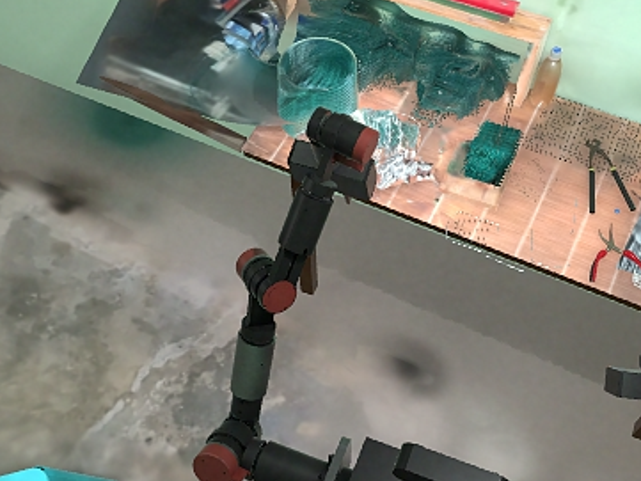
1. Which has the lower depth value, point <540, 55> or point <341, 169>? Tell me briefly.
Point <341, 169>, by the look of it.
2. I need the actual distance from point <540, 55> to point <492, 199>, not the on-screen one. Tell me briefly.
About 43 cm.
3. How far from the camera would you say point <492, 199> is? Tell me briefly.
Looks like 199 cm.
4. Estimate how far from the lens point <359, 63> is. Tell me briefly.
About 214 cm from the camera.
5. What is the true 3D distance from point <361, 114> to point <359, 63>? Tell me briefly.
Somewhere around 18 cm.
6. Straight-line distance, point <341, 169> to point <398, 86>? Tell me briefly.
Best guess: 99 cm.
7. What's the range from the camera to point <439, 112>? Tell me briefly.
Estimated at 217 cm.
